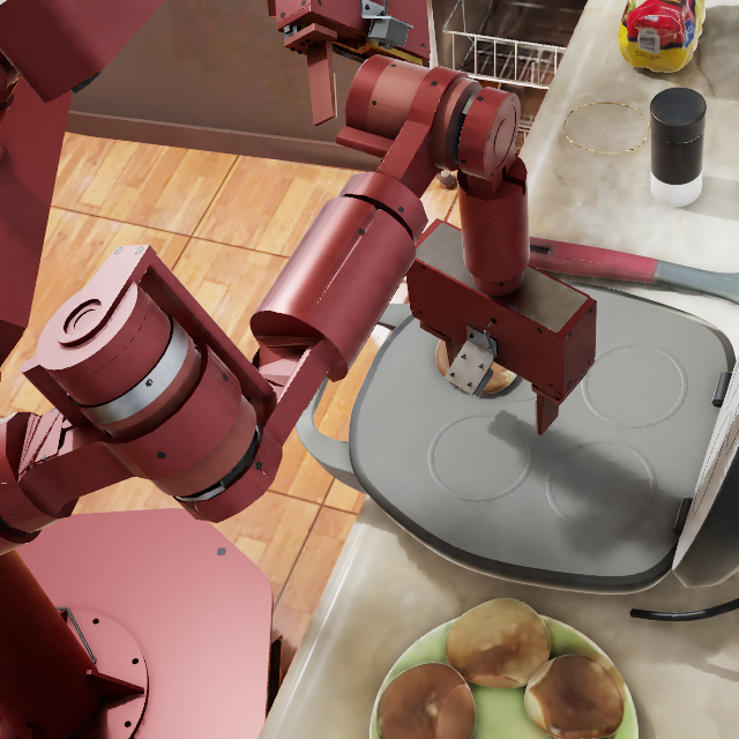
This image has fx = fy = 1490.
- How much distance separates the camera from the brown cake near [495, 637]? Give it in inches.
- Close to 45in.
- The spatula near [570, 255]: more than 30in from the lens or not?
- yep
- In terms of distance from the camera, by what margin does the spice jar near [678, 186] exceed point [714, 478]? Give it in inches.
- Roughly 14in.
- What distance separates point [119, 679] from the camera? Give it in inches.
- 75in from the camera.
